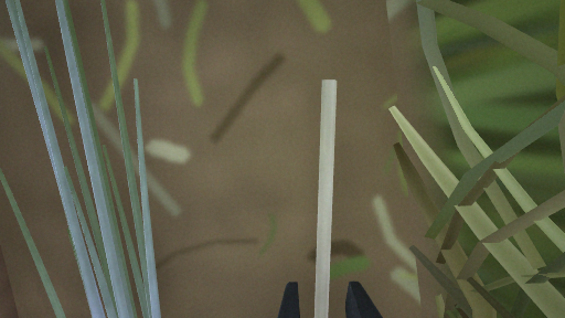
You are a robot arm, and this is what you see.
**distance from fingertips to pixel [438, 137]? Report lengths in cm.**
6.1 cm

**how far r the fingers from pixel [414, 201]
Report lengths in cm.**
4.3 cm

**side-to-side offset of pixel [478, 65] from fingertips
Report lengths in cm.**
3.1 cm to the right

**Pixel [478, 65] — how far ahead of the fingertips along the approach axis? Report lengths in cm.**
0.7 cm

